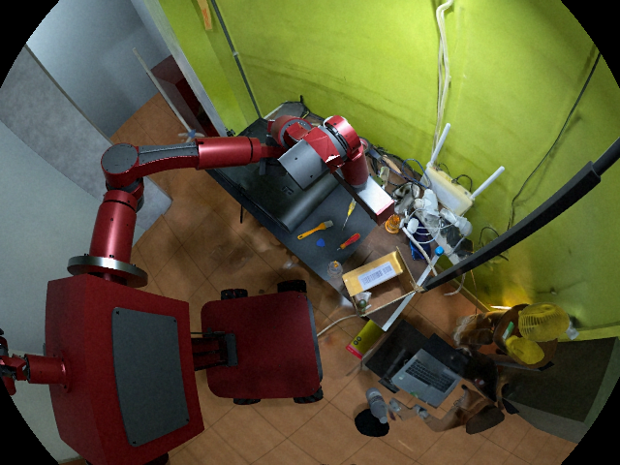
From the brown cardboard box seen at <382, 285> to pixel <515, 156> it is 59.3 centimetres.
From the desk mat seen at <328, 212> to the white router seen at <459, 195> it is 47.5 centimetres.
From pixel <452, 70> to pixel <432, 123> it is 21.8 centimetres.
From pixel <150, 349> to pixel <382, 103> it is 96.0 centimetres.
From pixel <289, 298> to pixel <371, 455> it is 120.9 centimetres.
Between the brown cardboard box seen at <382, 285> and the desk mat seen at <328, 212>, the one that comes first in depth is the brown cardboard box.
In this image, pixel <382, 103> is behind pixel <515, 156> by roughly 26.3 centimetres.
